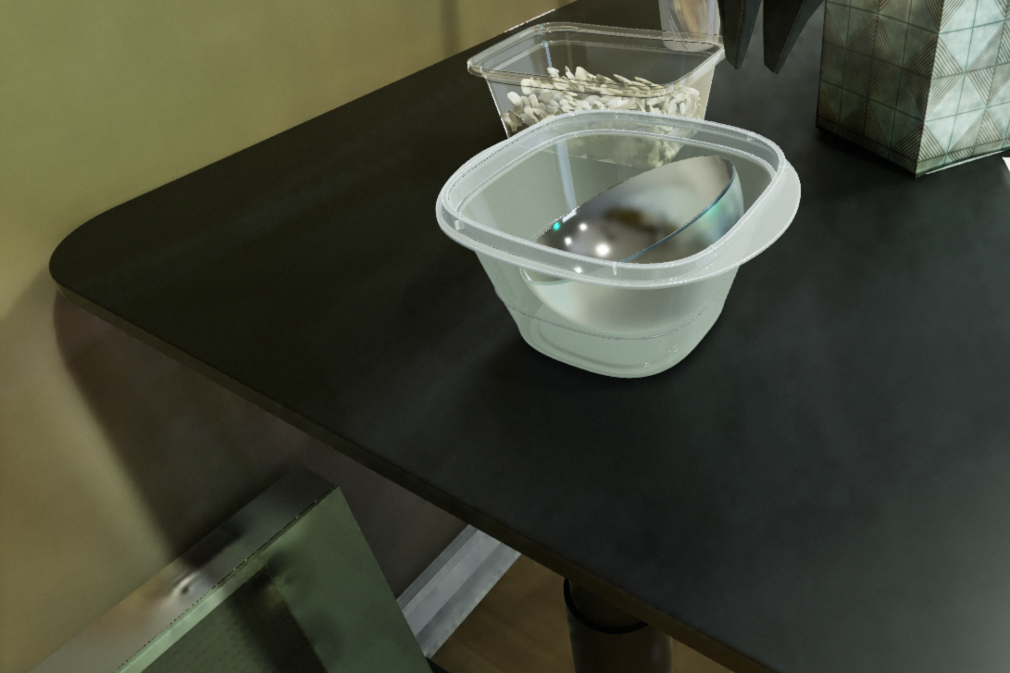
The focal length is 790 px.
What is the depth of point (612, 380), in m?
0.40
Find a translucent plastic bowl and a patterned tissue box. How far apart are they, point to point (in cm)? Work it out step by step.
Translucent plastic bowl: at (564, 296), depth ≈ 36.3 cm
Patterned tissue box: at (958, 16), depth ≈ 49.8 cm
Difference across the image ≈ 29.7 cm
Depth difference = 49.8 - 36.3 = 13.5 cm
Distance = √(difference across the image² + depth difference²) = √(29.7² + 13.5²) = 32.6 cm
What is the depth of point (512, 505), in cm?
33.8
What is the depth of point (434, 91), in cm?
77.5
